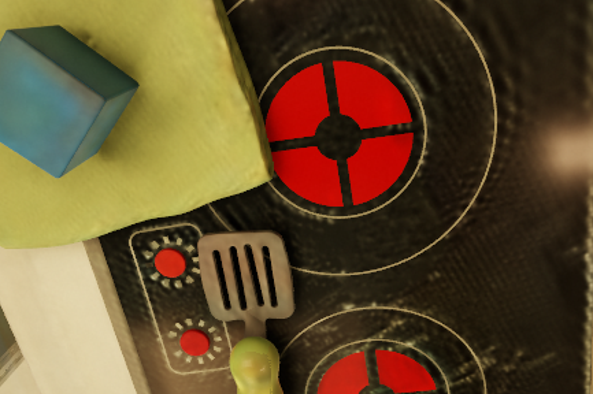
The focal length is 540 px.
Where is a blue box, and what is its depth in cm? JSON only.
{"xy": [47, 122], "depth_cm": 15.2}
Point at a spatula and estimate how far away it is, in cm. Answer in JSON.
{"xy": [266, 391], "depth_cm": 20.8}
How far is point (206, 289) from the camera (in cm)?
20.8
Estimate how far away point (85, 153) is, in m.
0.168
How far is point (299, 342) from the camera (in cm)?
22.1
